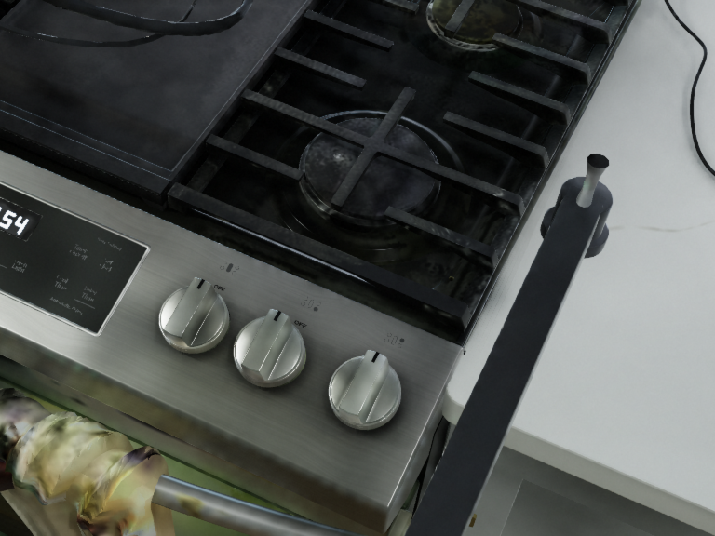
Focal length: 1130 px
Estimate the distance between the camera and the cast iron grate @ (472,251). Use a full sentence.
Seen from the camera, the cast iron grate @ (472,251) lies at a depth of 88.0 cm.
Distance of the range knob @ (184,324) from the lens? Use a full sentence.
From the lens, the range knob @ (184,324) is about 82.1 cm away.
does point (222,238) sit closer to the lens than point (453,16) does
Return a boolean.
true
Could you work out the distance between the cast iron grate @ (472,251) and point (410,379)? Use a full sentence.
A straight line from the cast iron grate @ (472,251) to point (410,379) would be 11.6 cm long.
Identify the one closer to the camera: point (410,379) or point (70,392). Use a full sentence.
Looking at point (410,379) and point (70,392), the camera sits closer to point (410,379).
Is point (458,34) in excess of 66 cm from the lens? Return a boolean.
true
